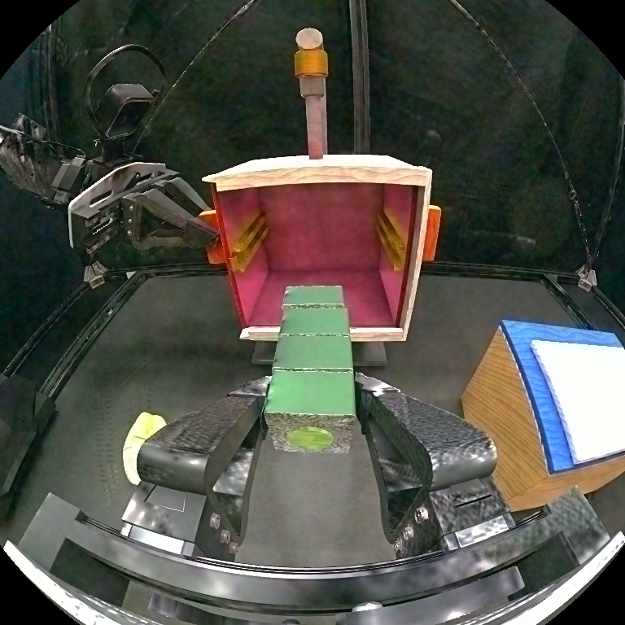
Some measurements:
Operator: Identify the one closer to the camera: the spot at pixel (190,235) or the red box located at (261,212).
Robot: the spot at pixel (190,235)
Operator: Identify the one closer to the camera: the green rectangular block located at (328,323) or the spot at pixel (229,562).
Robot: the spot at pixel (229,562)
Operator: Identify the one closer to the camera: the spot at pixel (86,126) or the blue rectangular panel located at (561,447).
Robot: the blue rectangular panel located at (561,447)
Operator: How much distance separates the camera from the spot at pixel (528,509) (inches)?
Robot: approximately 5 inches
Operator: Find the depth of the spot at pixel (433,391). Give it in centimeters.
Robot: approximately 25 centimeters
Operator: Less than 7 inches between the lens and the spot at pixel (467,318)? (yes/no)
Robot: no
